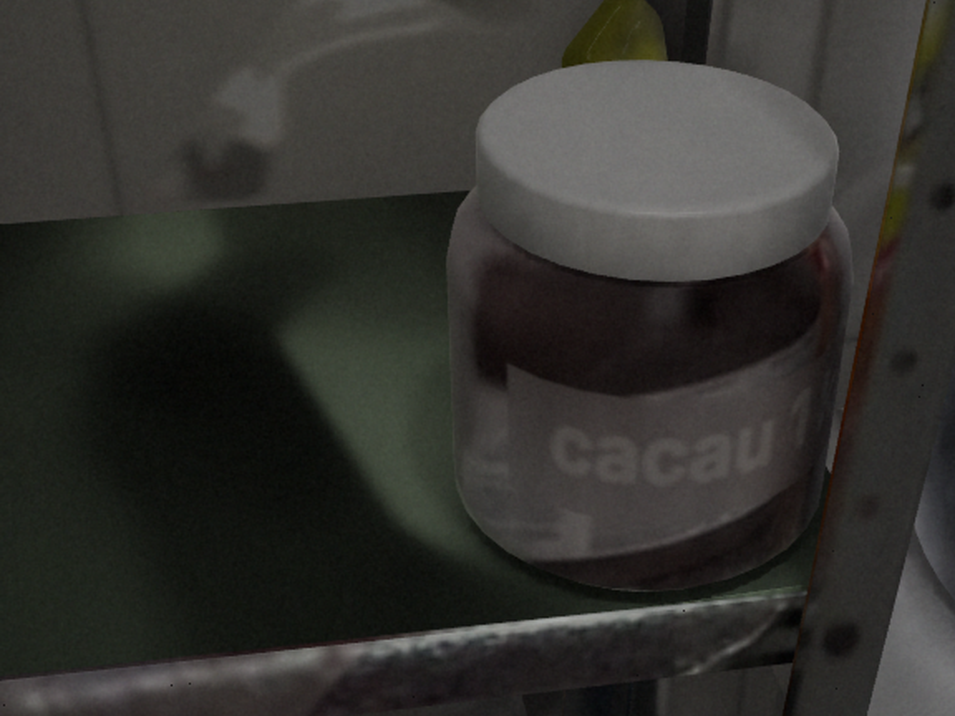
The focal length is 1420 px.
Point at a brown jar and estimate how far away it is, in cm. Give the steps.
Position in the image: (668, 464)
Endpoints: (451, 383), (833, 405)
Span in the image = √((833 - 451)² + (405 - 383)²) = 383 px
Physical span ≈ 10.7 cm
Depth = focal length · physical span / span in the image = 1420 · 10.7 / 383 = 39.7 cm
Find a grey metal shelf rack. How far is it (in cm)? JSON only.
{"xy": [876, 438], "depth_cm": 38.4}
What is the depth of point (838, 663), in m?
0.432
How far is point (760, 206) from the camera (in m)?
0.350
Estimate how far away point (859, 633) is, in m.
0.427
